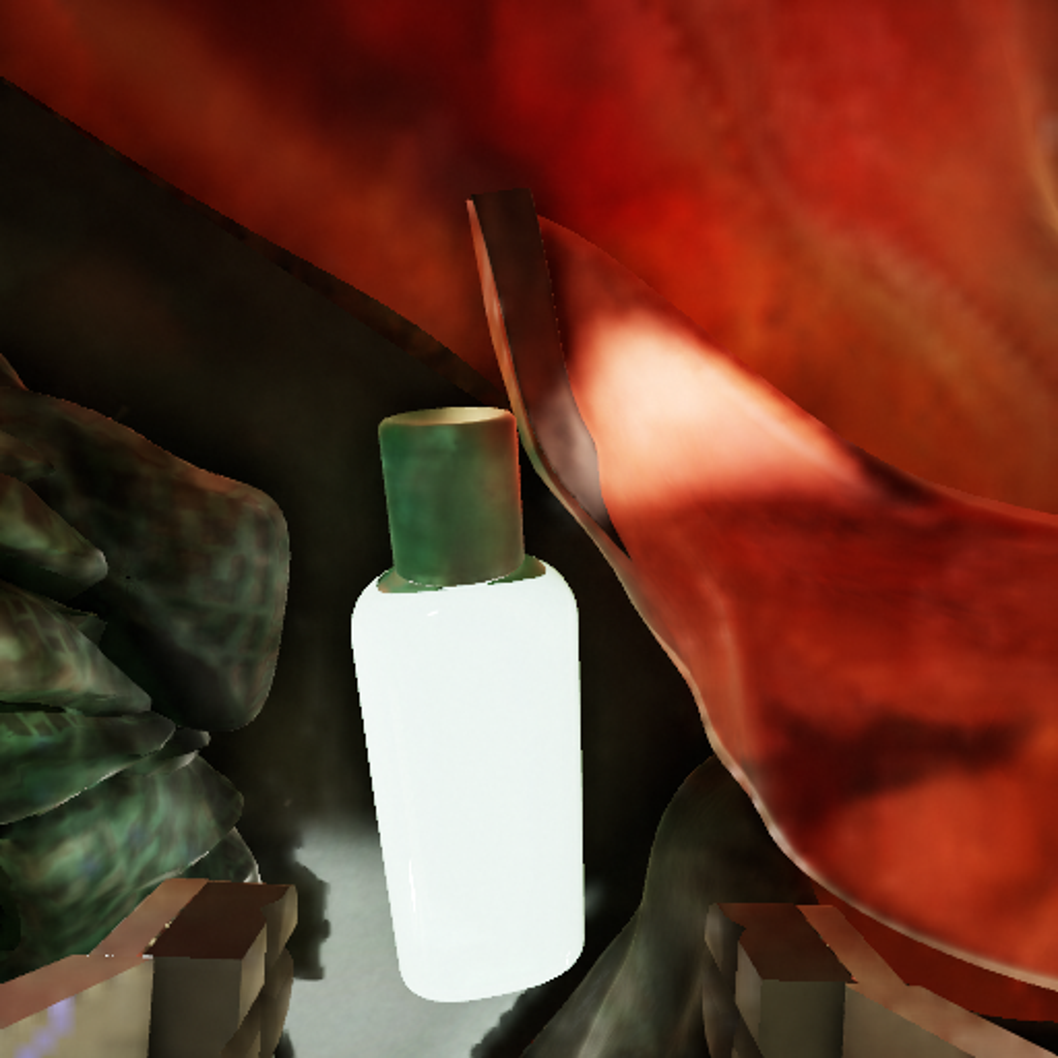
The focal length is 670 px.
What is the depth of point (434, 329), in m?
0.119
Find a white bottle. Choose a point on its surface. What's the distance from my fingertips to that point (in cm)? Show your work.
Where the fingertips would meet: pixel (501, 944), depth: about 8.3 cm
White bottle: pixel (492, 784), depth: about 11.7 cm
Forward = object depth - fingertip depth = 11.7 - 8.3 = 3.4 cm
Right of the fingertips: about -0.3 cm
Down from the fingertips: about -0.7 cm
Straight-line distance = sqrt(forward^2 + right^2 + down^2) = sqrt(3.4^2 + (-0.3)^2 + (-0.7)^2) = 3.5 cm
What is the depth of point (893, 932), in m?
0.121
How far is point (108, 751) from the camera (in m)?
0.089
